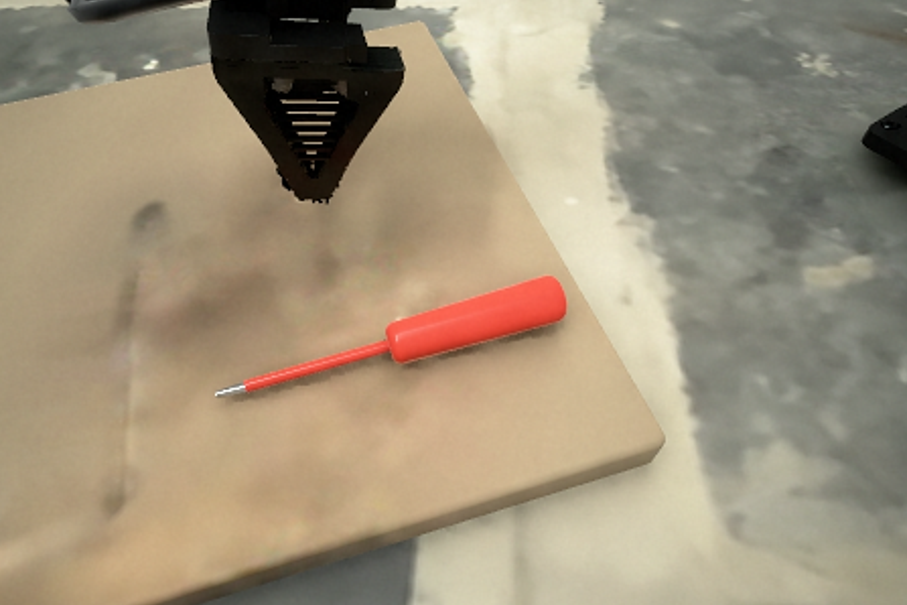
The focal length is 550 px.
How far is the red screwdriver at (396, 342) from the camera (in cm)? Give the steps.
True span ≈ 17.5 cm
Edges: (215, 395), (565, 294)
Span in pixels = √((565 − 215)² + (395 − 294)²) = 364 px
Distance = focal length × true span / span in pixels = 550 × 17.5 / 364 = 26.4 cm
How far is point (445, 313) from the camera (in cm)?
26.8
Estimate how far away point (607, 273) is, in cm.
33.6
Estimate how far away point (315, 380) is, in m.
0.276
